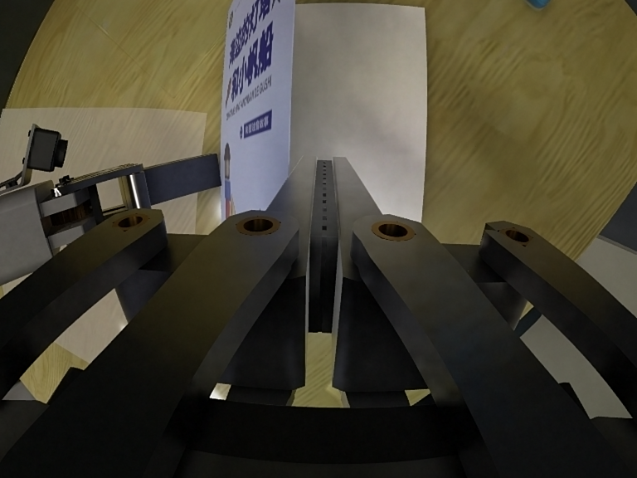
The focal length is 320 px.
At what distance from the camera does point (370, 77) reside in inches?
7.67

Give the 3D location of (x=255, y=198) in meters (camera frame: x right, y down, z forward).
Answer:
(-0.026, -0.017, 0.131)

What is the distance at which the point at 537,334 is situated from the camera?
96.0 centimetres

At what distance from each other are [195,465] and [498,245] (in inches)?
1.71

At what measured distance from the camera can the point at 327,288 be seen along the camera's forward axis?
56 mm

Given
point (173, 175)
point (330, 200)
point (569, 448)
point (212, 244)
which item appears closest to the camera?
point (569, 448)

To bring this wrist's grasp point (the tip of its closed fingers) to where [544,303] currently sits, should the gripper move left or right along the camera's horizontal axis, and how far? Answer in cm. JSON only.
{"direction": "right", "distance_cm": 2.6}

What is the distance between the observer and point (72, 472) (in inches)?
0.45

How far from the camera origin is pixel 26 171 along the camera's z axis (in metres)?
0.13

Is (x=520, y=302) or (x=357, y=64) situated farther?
(x=357, y=64)

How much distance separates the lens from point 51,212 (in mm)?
117

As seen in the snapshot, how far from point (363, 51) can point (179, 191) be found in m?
0.16

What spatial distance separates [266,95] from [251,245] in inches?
3.57

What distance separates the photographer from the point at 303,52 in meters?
0.20

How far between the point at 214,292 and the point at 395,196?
196 millimetres

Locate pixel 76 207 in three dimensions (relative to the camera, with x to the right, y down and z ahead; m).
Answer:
(-0.131, -0.017, 0.138)

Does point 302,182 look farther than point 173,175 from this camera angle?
No

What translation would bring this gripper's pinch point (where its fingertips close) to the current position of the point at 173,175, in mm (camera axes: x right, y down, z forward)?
(-95, -26, 87)

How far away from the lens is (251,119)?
0.428ft

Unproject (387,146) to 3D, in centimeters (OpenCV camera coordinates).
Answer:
(4.6, -6.2, 20.5)

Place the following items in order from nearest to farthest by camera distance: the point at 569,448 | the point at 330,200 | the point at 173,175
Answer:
1. the point at 569,448
2. the point at 330,200
3. the point at 173,175

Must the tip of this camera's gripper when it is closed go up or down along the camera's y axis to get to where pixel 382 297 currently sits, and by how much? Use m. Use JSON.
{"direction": "down", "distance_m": 0.021}

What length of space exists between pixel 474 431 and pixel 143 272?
0.04 meters

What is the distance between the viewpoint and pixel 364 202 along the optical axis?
63 mm

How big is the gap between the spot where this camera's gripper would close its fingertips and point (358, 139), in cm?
11.9

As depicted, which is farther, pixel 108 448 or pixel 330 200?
pixel 330 200
